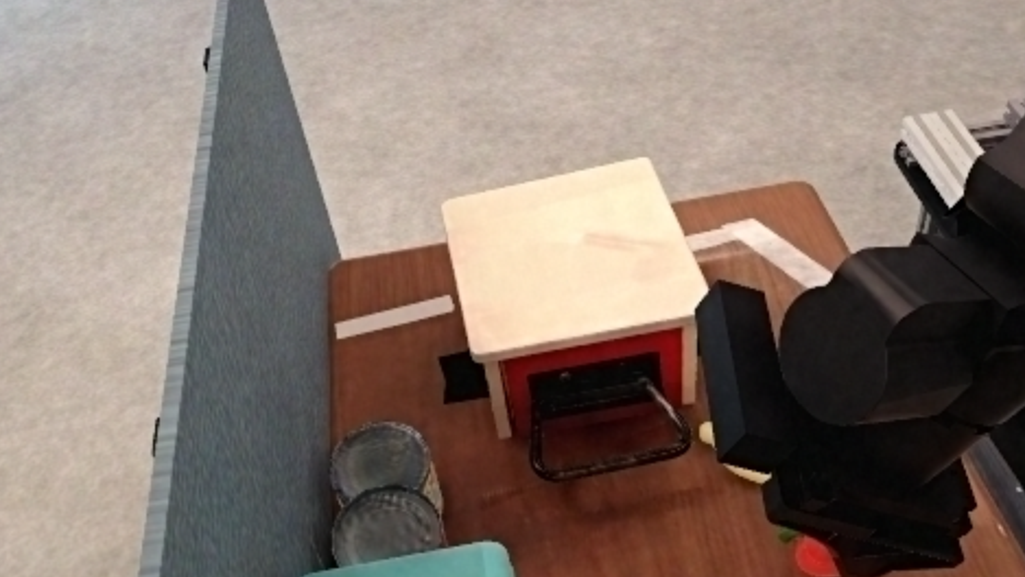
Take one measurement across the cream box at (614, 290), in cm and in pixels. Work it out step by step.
True span ≈ 15.2 cm
Edges: (463, 318), (701, 274)
Span in pixels = √((701 − 463)² + (318 − 274)²) = 242 px
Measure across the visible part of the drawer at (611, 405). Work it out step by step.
True span ≈ 11.3 cm
Edges: (513, 424), (681, 393)
Span in pixels = √((681 − 513)² + (424 − 393)²) = 171 px
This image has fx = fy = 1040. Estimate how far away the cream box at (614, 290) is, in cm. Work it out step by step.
Depth = focal length × true span / span in pixels = 1040 × 15.2 / 242 = 65.3 cm
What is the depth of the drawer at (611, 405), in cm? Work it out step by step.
Depth = focal length × true span / span in pixels = 1040 × 11.3 / 171 = 68.7 cm
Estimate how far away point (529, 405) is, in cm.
69.0
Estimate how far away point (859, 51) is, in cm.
200.6
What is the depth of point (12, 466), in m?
1.650
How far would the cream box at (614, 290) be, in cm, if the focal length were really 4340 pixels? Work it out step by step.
Depth = focal length × true span / span in pixels = 4340 × 15.2 / 242 = 272.6 cm
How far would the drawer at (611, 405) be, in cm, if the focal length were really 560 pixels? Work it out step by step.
Depth = focal length × true span / span in pixels = 560 × 11.3 / 171 = 37.0 cm
